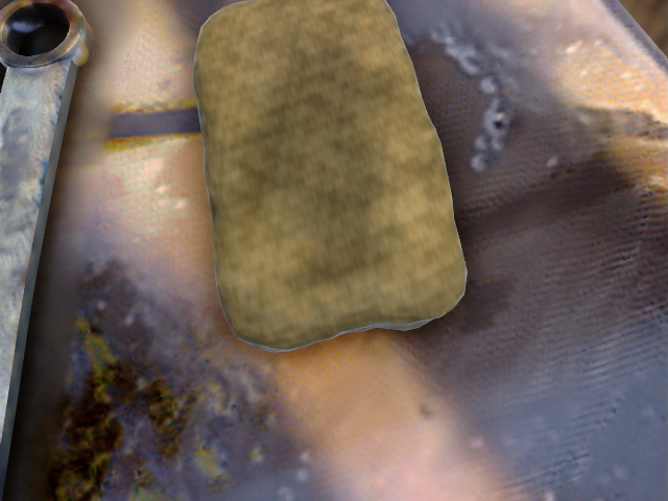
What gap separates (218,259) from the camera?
14.8 cm

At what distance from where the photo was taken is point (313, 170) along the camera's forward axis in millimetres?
153

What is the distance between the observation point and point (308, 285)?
14.4 cm

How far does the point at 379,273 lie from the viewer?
145 mm

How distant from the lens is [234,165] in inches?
6.08

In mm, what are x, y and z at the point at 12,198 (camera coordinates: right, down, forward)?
(-89, -14, 161)

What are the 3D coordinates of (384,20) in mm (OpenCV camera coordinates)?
(15, -67, 171)

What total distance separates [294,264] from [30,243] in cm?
7.4

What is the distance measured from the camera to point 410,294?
14.4cm

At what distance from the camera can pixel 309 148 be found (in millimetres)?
155

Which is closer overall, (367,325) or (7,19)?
(367,325)

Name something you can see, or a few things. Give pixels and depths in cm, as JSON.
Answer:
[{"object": "brown sponge", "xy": [305, 217], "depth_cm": 14.9}]

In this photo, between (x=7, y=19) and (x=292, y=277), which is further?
(x=7, y=19)

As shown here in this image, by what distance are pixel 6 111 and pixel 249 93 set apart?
0.073 metres

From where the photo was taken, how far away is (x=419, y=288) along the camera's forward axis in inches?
5.67

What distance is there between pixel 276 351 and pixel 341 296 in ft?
0.077

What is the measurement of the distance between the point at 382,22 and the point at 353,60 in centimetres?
1.7
